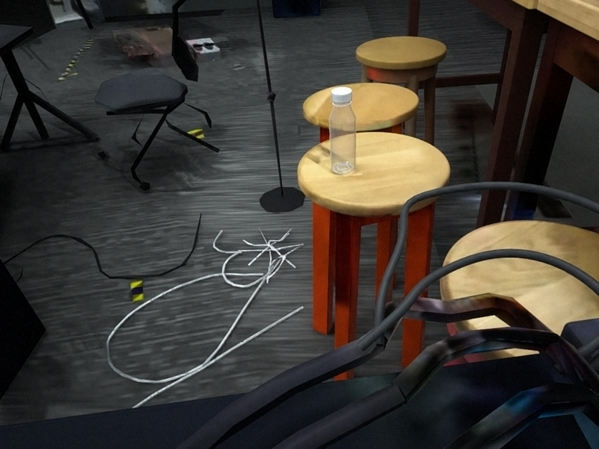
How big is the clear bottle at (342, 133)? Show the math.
True size ≈ 17.9 cm
Opposite edges: (342, 87), (342, 174)
Size in pixels = 174 - 87 = 87 px
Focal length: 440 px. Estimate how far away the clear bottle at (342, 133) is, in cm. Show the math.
Depth = focal length · true size / size in pixels = 440 · 17.9 / 87 = 90.5 cm
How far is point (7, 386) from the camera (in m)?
1.32
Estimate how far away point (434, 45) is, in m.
1.62
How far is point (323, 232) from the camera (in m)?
1.15
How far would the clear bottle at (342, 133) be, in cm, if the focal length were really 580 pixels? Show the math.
Depth = focal length · true size / size in pixels = 580 · 17.9 / 87 = 119.3 cm
